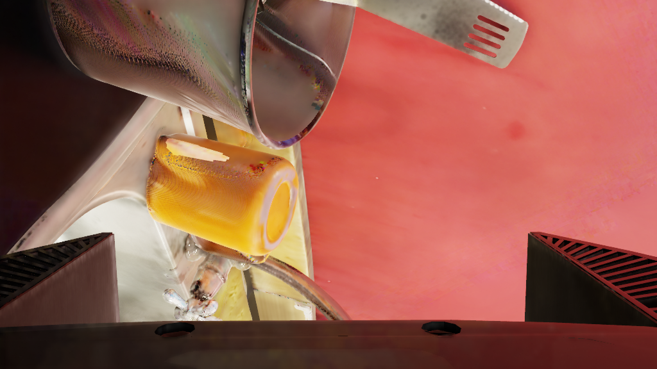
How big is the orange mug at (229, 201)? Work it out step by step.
True span ≈ 12.4 cm
Endpoints: (147, 180), (293, 217)
Span in the image = √((293 - 147)² + (217 - 180)²) = 151 px
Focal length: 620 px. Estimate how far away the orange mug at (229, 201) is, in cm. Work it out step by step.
Distance from the camera = focal length · true span / span in the image = 620 · 12.4 / 151 = 50.9 cm
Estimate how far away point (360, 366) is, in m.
0.048
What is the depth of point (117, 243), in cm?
58.5
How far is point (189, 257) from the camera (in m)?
0.599
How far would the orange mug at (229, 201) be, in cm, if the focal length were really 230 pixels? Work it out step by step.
Distance from the camera = focal length · true span / span in the image = 230 · 12.4 / 151 = 18.9 cm
